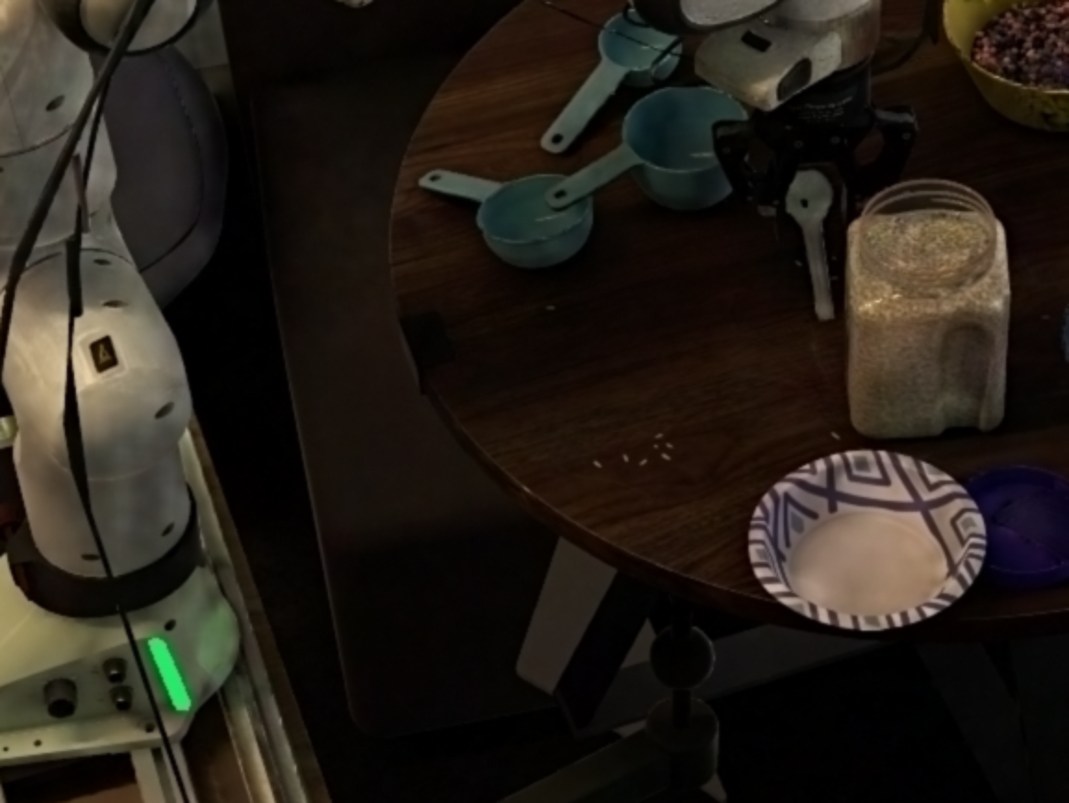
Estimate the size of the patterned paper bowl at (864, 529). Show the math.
Actual span ≈ 14.8 cm
Opposite edges: (748, 540), (985, 540)
Span in the image = 985 - 748 = 237 px
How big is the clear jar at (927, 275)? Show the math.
Actual span ≈ 16.9 cm
Opposite edges: (927, 179), (927, 435)
Span in the image = 435 - 179 = 256 px
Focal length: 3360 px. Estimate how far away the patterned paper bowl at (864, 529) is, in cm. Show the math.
Depth = focal length · actual span / span in the image = 3360 · 14.8 / 237 = 209.8 cm
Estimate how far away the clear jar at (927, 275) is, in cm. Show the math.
Depth = focal length · actual span / span in the image = 3360 · 16.9 / 256 = 221.8 cm
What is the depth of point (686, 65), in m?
2.52
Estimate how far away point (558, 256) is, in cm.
234.1
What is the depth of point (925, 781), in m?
2.55
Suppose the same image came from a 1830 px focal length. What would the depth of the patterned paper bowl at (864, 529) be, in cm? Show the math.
Depth = focal length · actual span / span in the image = 1830 · 14.8 / 237 = 114.3 cm
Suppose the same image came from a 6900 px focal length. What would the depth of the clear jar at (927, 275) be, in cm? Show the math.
Depth = focal length · actual span / span in the image = 6900 · 16.9 / 256 = 455.5 cm
